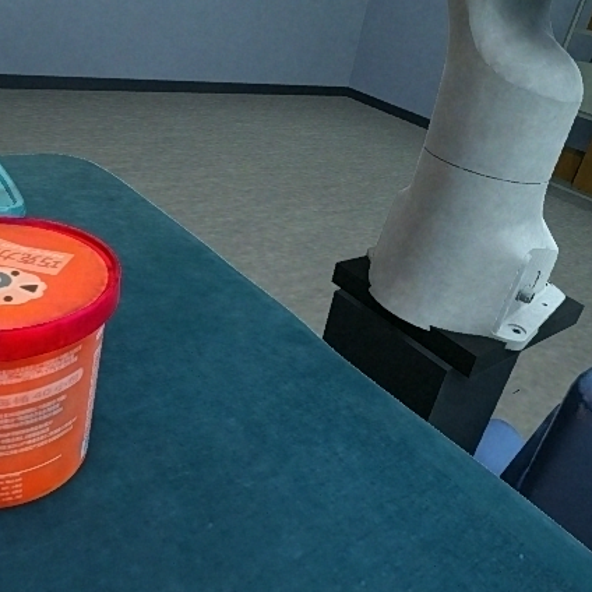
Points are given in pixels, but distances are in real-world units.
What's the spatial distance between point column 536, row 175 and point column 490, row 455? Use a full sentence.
The real-world distance between point column 536, row 175 and point column 490, row 455 is approximately 59.6 centimetres.
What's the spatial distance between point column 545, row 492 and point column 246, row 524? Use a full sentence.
The real-world distance between point column 545, row 492 and point column 246, row 524 is approximately 32.1 centimetres.
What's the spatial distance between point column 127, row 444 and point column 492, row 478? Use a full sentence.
The real-world distance between point column 127, row 444 and point column 492, row 478 is approximately 23.7 centimetres.
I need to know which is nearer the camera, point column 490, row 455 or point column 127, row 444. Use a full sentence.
Of point column 490, row 455 and point column 127, row 444, nearest the camera position is point column 127, row 444.
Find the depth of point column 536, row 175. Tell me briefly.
The depth at point column 536, row 175 is 47.2 centimetres.
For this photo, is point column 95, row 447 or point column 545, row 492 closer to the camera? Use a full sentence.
Of point column 95, row 447 and point column 545, row 492, the shallower in depth is point column 95, row 447.
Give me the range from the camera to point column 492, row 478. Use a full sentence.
Point column 492, row 478 appears at a camera distance of 40.2 centimetres.
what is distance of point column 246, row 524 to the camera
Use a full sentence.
The estimated depth of point column 246, row 524 from the camera is 33.3 centimetres.
